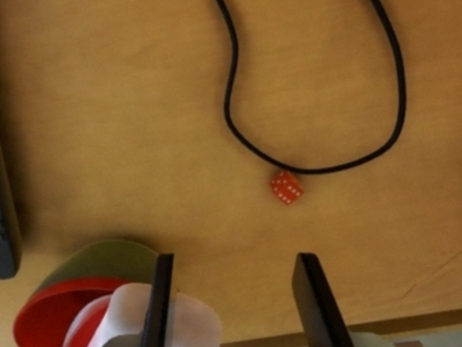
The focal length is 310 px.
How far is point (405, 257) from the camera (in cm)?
26.6
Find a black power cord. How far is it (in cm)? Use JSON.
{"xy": [387, 145], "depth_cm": 16.8}
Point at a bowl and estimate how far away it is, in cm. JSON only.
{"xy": [129, 267], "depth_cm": 20.4}
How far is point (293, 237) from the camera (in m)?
0.248
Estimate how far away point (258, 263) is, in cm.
26.3
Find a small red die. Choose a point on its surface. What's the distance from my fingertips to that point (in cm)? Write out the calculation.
Where the fingertips would meet: pixel (234, 264), depth ≈ 12.0 cm
Small red die: pixel (289, 192), depth ≈ 20.4 cm
Forward = object depth − fingertip depth = 20.4 − 12.0 = 8.4 cm
Right of the fingertips ≈ 4.4 cm
Down from the fingertips ≈ -1.4 cm
Straight-line distance = √(forward² + right² + down²) = √(8.4² + 4.4² + (-1.4)²) = 9.6 cm
